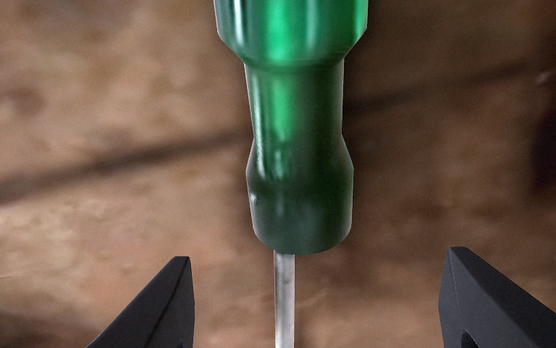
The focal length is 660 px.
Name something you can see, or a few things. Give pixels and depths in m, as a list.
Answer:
- green handled screwdriver (289, 96): 0.099 m

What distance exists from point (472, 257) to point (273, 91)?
42 millimetres

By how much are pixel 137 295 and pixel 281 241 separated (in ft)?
0.093

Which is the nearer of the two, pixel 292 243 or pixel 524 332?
pixel 524 332

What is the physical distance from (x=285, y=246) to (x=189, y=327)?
0.022 m

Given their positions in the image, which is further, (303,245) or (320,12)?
(303,245)

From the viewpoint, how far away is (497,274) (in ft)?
0.324

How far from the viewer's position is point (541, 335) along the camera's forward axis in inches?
3.12

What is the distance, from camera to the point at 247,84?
104mm

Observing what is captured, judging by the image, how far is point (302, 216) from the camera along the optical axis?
4.35 inches

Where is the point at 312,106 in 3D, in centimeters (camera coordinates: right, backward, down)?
(0.5, -10.1, -1.0)

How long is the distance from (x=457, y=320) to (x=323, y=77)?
45 mm

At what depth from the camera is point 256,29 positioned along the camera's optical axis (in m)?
0.090

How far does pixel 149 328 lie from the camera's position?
3.40 inches

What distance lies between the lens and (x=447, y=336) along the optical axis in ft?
0.370

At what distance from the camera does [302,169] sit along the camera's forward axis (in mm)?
107

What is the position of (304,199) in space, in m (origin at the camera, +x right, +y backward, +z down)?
(0.004, -0.109, 0.004)
